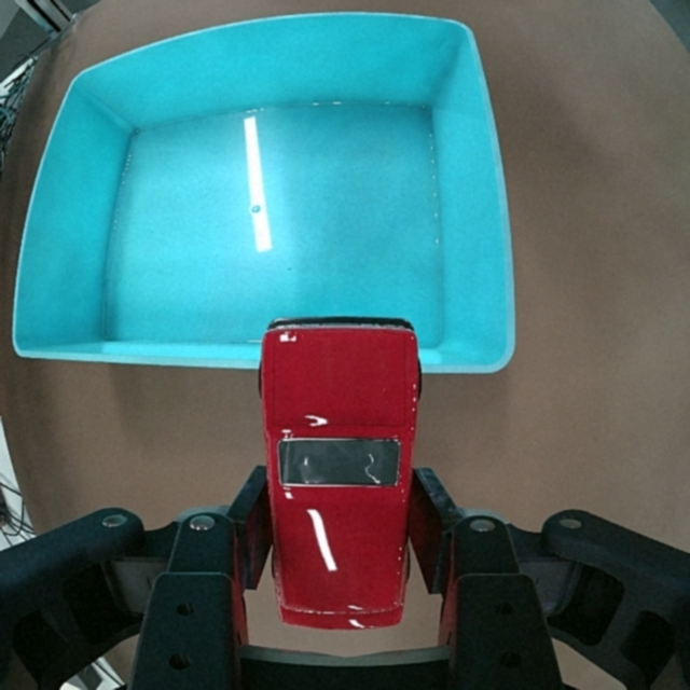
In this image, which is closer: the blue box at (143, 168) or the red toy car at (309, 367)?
The red toy car.
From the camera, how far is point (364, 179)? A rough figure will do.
26 centimeters.
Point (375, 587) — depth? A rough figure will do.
8 centimeters.
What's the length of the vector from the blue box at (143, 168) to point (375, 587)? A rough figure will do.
36 centimeters.
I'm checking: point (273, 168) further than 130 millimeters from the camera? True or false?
True.
